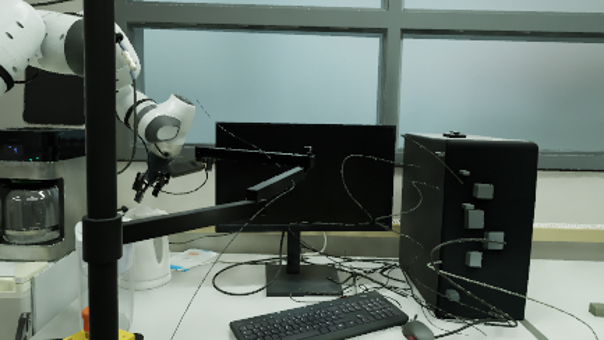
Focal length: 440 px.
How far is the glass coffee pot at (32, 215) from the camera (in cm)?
117.6
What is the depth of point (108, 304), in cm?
51.4
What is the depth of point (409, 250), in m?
1.484
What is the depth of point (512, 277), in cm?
118.6
